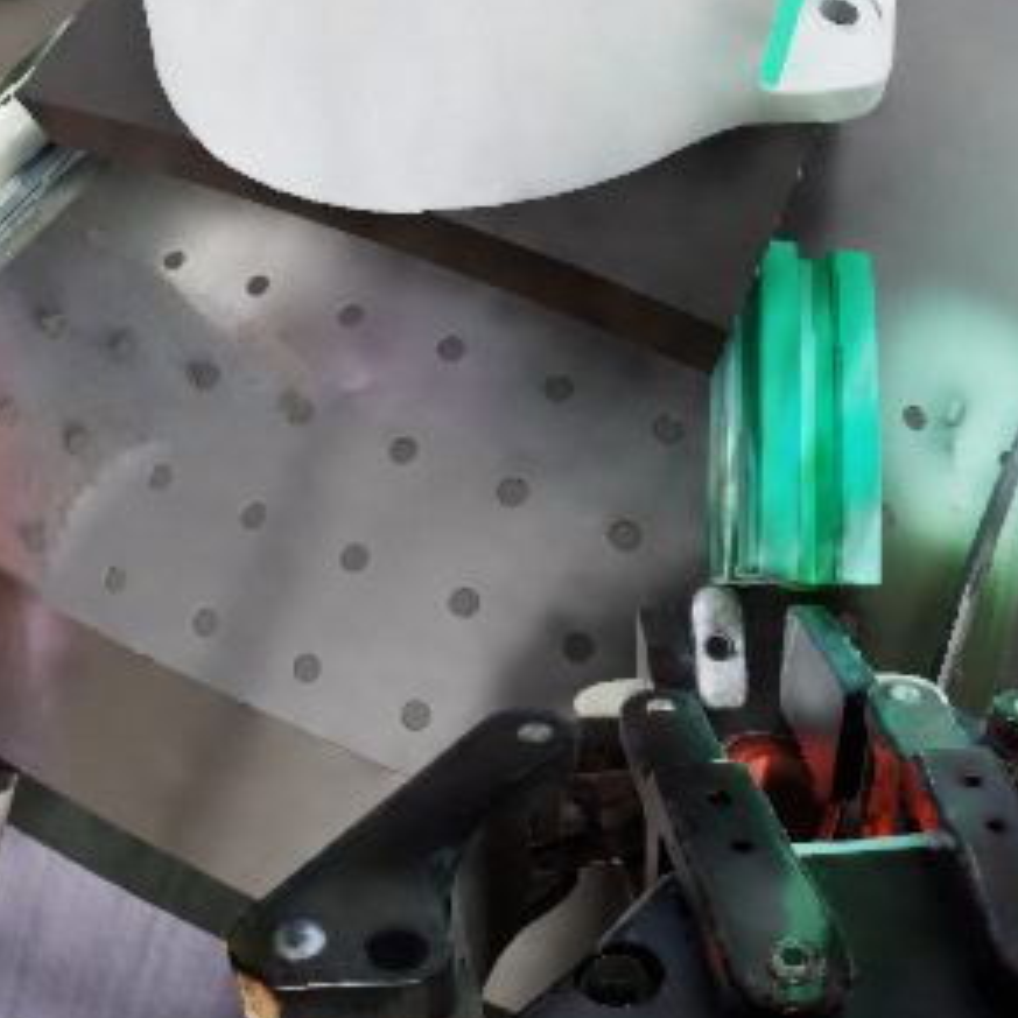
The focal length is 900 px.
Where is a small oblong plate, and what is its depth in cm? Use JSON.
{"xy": [715, 603], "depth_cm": 17.9}
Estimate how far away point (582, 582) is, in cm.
18.6
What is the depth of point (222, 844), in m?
0.193
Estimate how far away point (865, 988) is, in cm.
7.5
